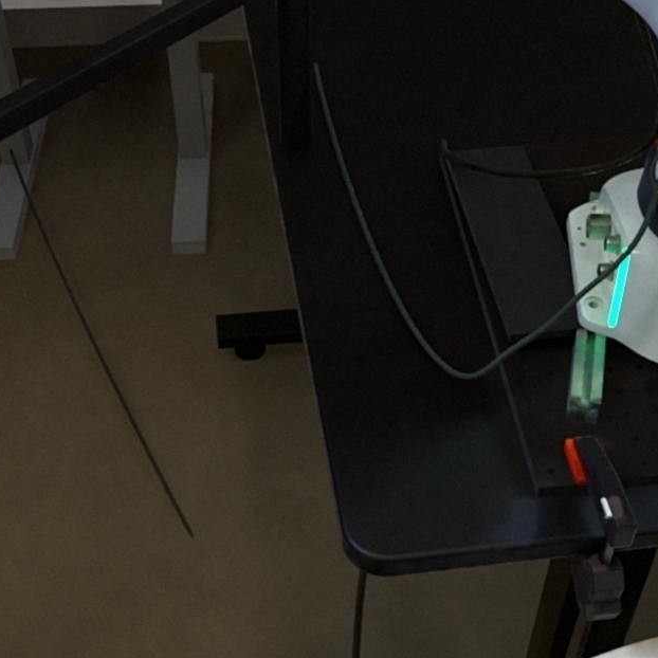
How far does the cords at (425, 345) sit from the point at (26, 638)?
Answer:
3.4 feet.
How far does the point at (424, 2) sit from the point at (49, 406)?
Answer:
3.4 feet.
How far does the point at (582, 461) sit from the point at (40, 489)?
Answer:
4.2 feet.
